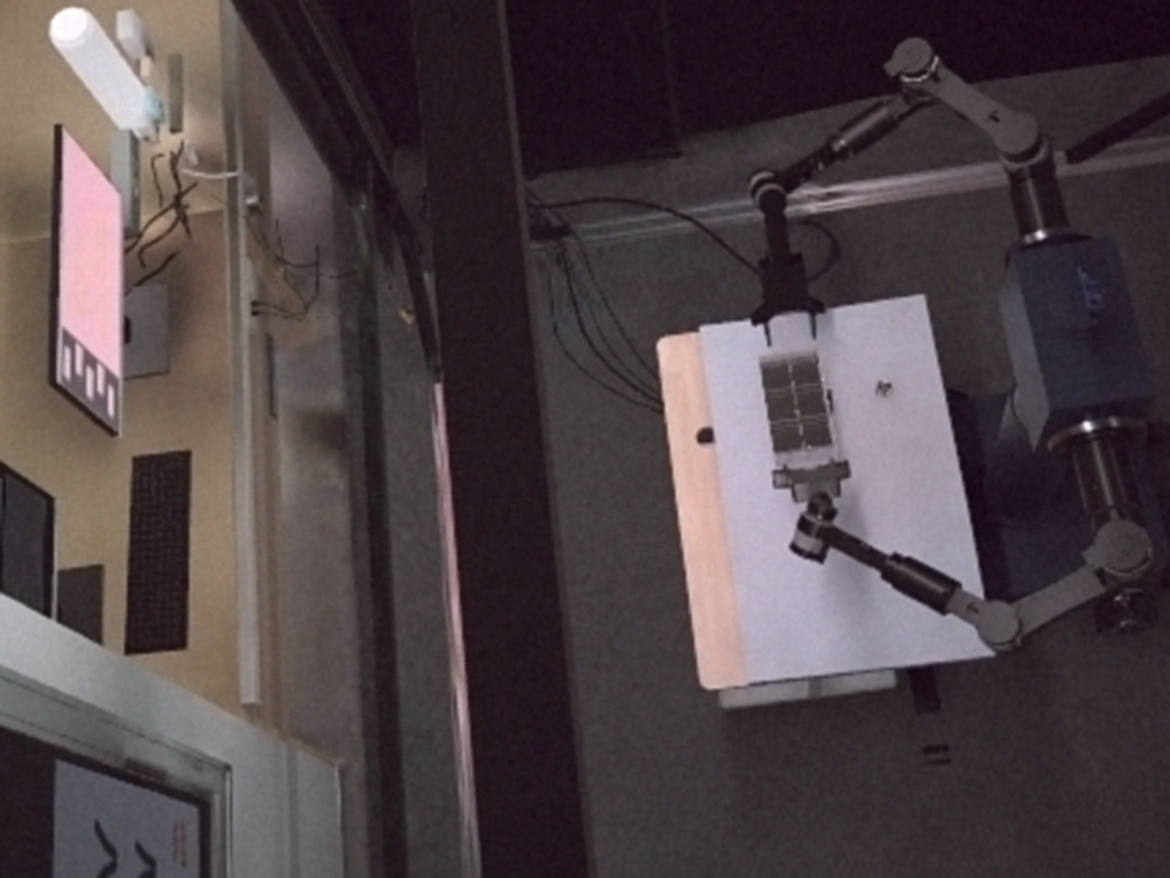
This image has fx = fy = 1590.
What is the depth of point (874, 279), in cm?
418.0
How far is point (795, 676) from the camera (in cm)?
320.8
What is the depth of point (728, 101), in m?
4.273
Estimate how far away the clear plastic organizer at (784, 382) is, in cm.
333.9
